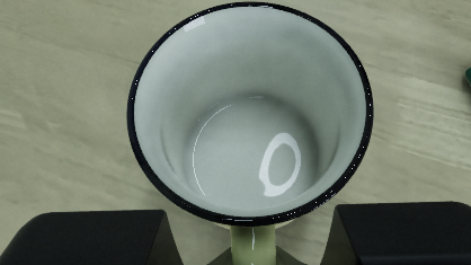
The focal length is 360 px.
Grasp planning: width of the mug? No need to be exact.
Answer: 0.09 metres.
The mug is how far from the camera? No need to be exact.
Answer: 0.21 metres.
